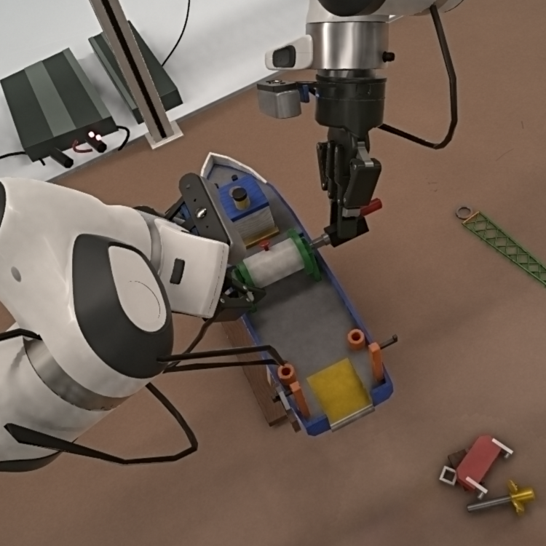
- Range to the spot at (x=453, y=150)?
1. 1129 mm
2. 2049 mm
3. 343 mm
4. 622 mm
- 1. 1129 mm
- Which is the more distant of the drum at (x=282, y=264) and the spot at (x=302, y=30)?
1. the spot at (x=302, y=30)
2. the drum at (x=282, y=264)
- 1. the spot at (x=302, y=30)
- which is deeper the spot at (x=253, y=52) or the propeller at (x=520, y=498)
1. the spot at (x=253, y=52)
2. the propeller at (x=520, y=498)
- 1. the spot at (x=253, y=52)
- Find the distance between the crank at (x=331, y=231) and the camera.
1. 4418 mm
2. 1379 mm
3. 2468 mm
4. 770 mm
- 4. 770 mm
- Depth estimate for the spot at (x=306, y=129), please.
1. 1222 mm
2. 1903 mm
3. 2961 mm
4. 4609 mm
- 1. 1222 mm
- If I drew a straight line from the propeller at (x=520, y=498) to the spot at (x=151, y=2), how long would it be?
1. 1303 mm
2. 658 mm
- 1. 1303 mm
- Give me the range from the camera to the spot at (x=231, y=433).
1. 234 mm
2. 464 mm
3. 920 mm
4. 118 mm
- 3. 920 mm
